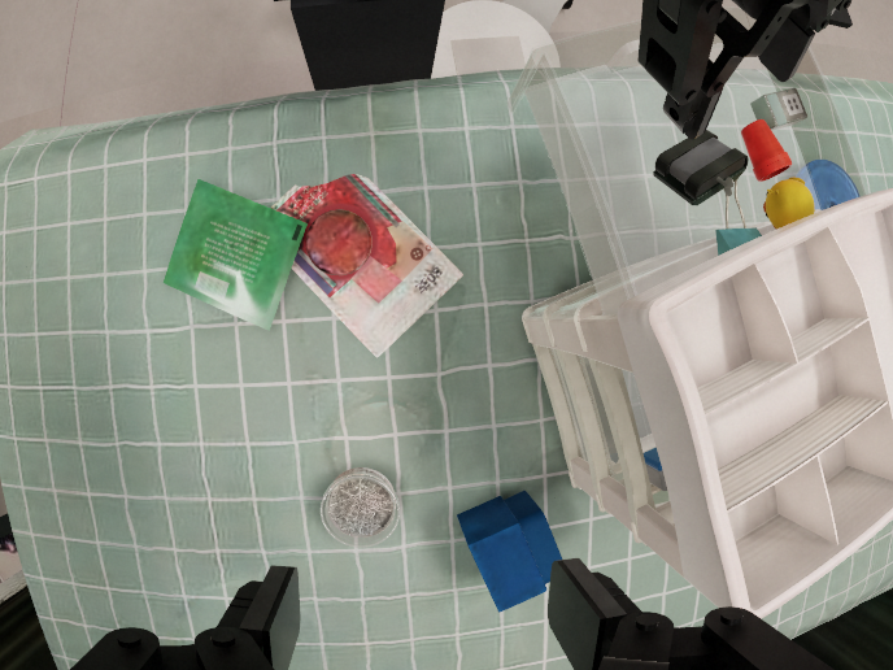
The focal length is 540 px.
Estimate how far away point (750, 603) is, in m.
0.17
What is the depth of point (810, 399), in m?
0.22
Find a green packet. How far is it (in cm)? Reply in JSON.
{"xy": [251, 257], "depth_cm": 41.2}
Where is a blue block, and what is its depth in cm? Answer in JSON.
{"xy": [517, 566], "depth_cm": 33.4}
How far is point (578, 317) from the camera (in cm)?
28.8
